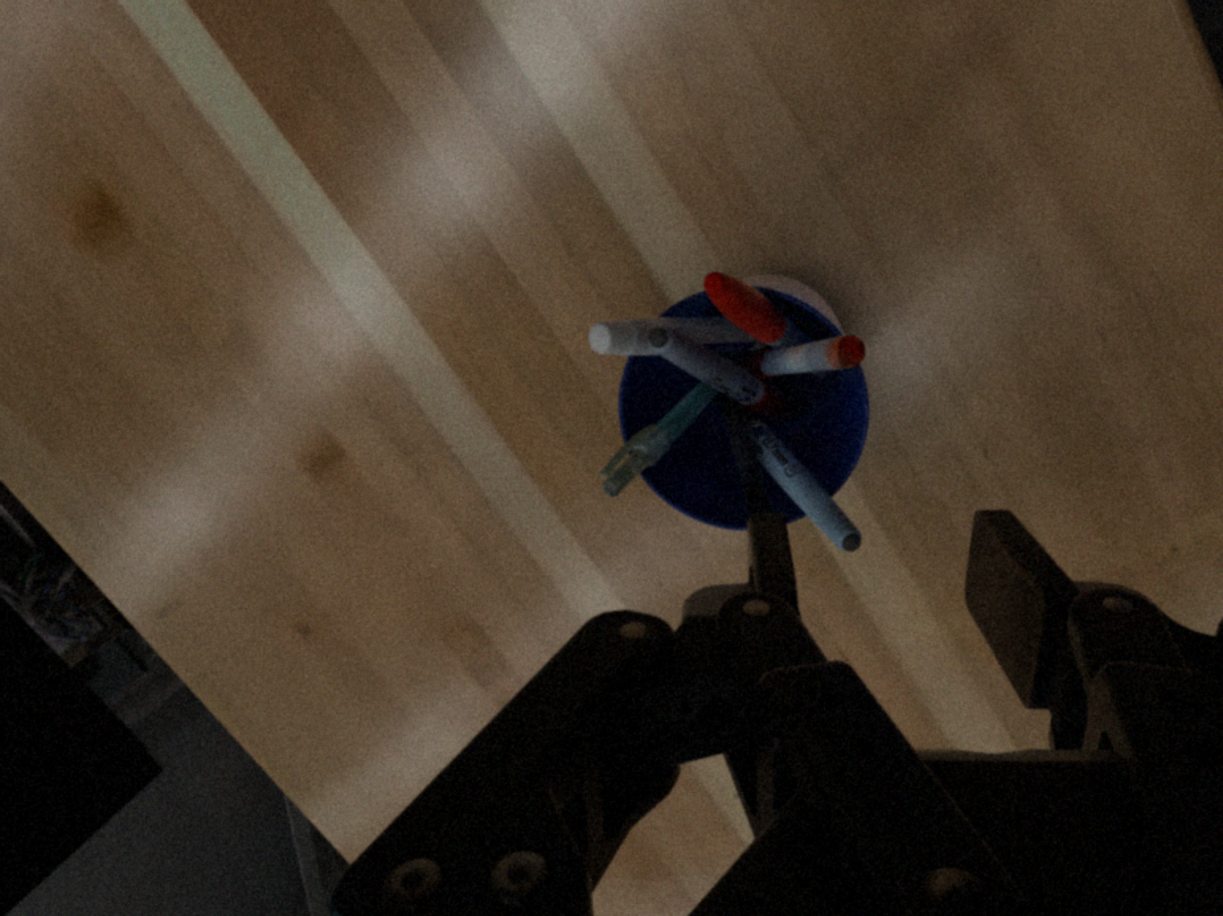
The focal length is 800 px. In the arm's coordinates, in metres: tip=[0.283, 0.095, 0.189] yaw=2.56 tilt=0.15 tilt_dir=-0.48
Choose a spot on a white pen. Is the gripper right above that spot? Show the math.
White pen: pixel (853, 350)
Spot straight below the gripper: (861, 405)
Gap right in the image ≈ -0.006 m
Gap up in the image ≈ 0.032 m
Image right, in the arm's axes = (cos(yaw), sin(yaw)) = (cos(2.56), sin(2.56)) = (-0.836, 0.549)
Image up, in the arm's axes = (-sin(yaw), cos(yaw)) = (-0.549, -0.836)
Move = gap right × image right + gap up × image up = -0.006 × (-0.836, 0.549) + 0.032 × (-0.549, -0.836) = (-0.013, -0.030) m
Goal = tip + move = (0.283, 0.095) + (-0.013, -0.030) = (0.270, 0.065) m
Distance to move = √((-0.013)² + (-0.030)²) = 0.033 m
Lined up (within 0.02 m)? 0.033 ≥ 0.02, so no
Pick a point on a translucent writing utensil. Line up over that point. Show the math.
Translucent writing utensil: pixel (648, 452)
Spot straight below the gripper: (861, 405)
Gap right in the image ≈ -0.069 m
Gap up in the image ≈ -0.010 m
Image right, in the arm's axes = (cos(yaw), sin(yaw)) = (cos(2.56), sin(2.56)) = (-0.836, 0.549)
Image up, in the arm's axes = (-sin(yaw), cos(yaw)) = (-0.549, -0.836)
Move = gap right × image right + gap up × image up = -0.069 × (-0.836, 0.549) + (-0.010) × (-0.549, -0.836) = (0.063, -0.030) m
Goal = tip + move = (0.283, 0.095) + (0.063, -0.030) = (0.346, 0.065) m
Distance to move = √(0.063² + (-0.030)²) = 0.070 m
Lined up to begin with (within 0.02 m)? 0.070 ≥ 0.02, so no
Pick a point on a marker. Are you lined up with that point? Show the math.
Marker: pixel (715, 368)
Spot straight below the gripper: (861, 405)
Gap right in the image ≈ -0.046 m
Gap up in the image ≈ 0.017 m
Image right, in the arm's axes = (cos(yaw), sin(yaw)) = (cos(2.56), sin(2.56)) = (-0.836, 0.549)
Image up, in the arm's axes = (-sin(yaw), cos(yaw)) = (-0.549, -0.836)
Move = gap right × image right + gap up × image up = -0.046 × (-0.836, 0.549) + 0.017 × (-0.549, -0.836) = (0.029, -0.039) m
Goal = tip + move = (0.283, 0.095) + (0.029, -0.039) = (0.312, 0.056) m
Distance to move = √(0.029² + (-0.039)²) = 0.049 m
Lined up (within 0.02 m)? 0.049 ≥ 0.02, so no
